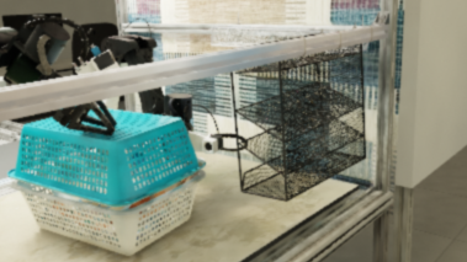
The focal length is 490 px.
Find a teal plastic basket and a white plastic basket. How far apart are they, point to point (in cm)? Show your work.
Teal plastic basket: at (125, 137), depth ≈ 87.8 cm
White plastic basket: at (129, 229), depth ≈ 88.0 cm
Difference across the image ≈ 16.7 cm
Depth difference = 88.0 - 87.8 = 0.2 cm
Distance = sqrt(difference across the image^2 + depth difference^2) = sqrt(16.7^2 + 0.2^2) = 16.7 cm
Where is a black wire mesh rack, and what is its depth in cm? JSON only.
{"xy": [311, 182], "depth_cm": 98.5}
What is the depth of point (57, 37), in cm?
81.7
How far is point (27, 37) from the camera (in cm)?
82.9
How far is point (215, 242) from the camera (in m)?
0.947
